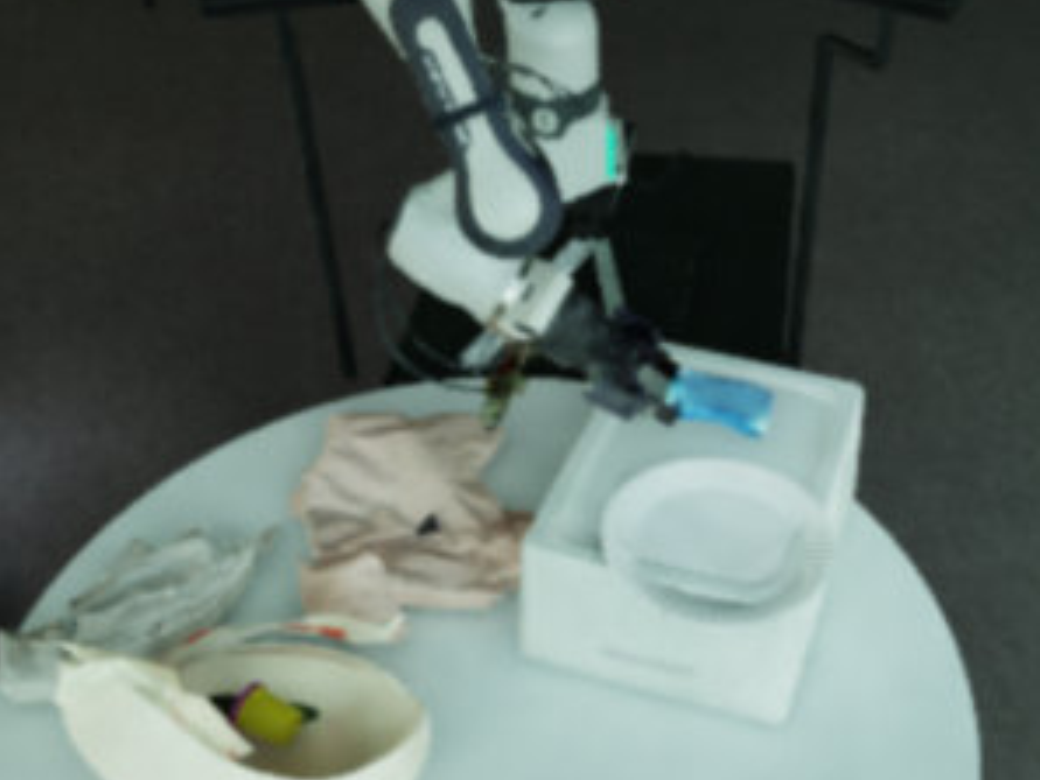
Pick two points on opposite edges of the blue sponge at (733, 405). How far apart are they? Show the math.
True span ≈ 11.1 cm
Opposite edges: (668, 388), (770, 415)
Span in the image = √((770 − 668)² + (415 − 388)²) = 106 px
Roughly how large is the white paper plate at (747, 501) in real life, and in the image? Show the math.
True span ≈ 22.6 cm
Opposite edges: (602, 543), (836, 543)
Span in the image = 836 − 602 = 234 px
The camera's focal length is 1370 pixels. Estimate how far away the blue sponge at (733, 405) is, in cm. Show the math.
Distance = focal length × true span ÷ span in the image = 1370 × 11.1 ÷ 106 = 143.5 cm
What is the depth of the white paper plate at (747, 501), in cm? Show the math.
Distance = focal length × true span ÷ span in the image = 1370 × 22.6 ÷ 234 = 132.3 cm
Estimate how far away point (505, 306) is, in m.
1.373
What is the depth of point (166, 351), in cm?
301.7
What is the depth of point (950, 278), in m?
3.228
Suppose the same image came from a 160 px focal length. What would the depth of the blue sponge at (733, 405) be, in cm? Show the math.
Distance = focal length × true span ÷ span in the image = 160 × 11.1 ÷ 106 = 16.8 cm
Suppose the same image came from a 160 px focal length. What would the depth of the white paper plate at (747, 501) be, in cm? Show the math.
Distance = focal length × true span ÷ span in the image = 160 × 22.6 ÷ 234 = 15.5 cm
